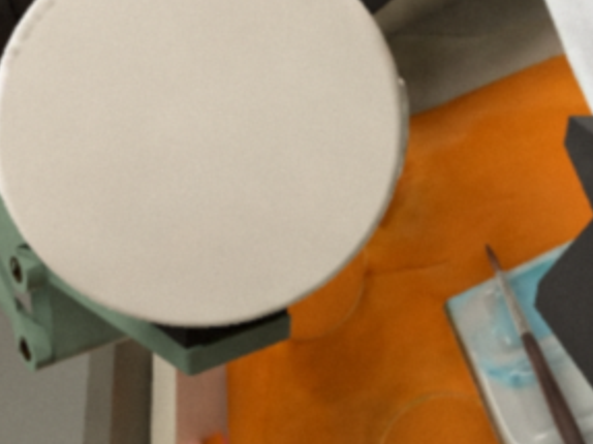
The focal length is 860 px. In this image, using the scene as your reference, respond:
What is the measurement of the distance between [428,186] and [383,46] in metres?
0.396

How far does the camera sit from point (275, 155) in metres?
0.121

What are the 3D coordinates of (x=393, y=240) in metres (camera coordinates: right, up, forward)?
(0.054, -0.011, 0.500)

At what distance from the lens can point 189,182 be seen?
12.1cm

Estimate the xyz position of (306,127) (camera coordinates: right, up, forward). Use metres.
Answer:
(0.001, 0.013, 0.119)

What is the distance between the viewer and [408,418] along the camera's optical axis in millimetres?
438

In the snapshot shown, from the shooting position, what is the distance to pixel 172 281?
0.415ft

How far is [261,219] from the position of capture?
0.407 ft

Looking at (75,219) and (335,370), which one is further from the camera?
(335,370)

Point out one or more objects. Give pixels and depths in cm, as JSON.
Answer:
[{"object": "white lid", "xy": [226, 172], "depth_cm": 12.1}]

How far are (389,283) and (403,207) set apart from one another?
49 mm

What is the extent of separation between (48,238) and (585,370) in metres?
0.074

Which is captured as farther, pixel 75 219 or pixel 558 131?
pixel 558 131

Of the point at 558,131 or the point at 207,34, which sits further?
the point at 558,131

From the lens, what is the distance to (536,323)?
1.352 feet

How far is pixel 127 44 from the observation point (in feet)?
0.368

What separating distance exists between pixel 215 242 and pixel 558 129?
391 mm

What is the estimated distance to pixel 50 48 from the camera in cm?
11.1
